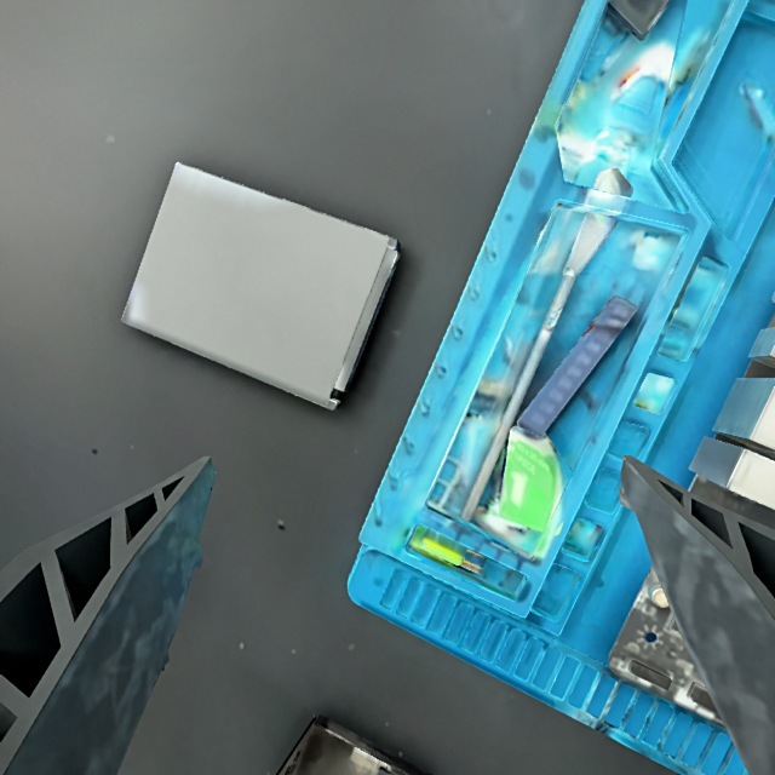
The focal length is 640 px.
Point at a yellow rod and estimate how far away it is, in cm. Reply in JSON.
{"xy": [430, 540], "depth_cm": 24.0}
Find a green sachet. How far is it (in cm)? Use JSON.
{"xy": [534, 499], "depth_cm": 23.4}
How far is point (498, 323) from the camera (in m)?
0.23
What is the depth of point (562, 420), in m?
0.24
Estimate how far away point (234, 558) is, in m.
0.27
